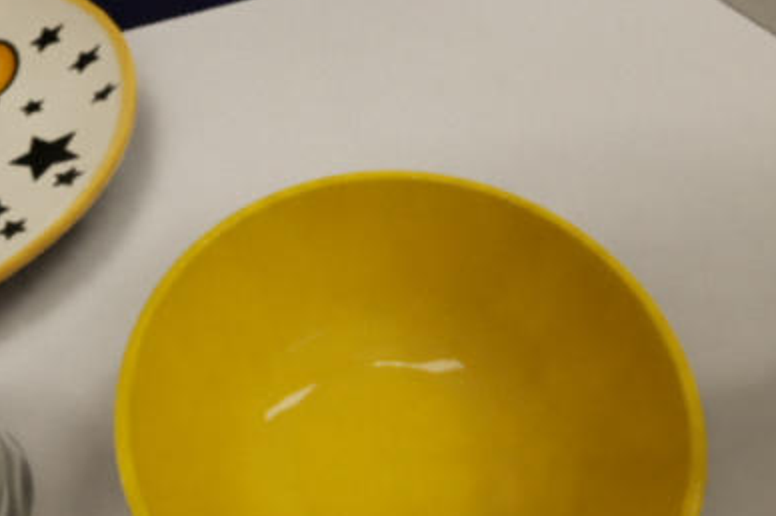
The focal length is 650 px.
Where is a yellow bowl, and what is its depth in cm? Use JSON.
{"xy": [411, 417], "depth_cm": 17.9}
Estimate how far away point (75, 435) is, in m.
0.189
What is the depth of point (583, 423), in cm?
15.7
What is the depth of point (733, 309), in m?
0.202
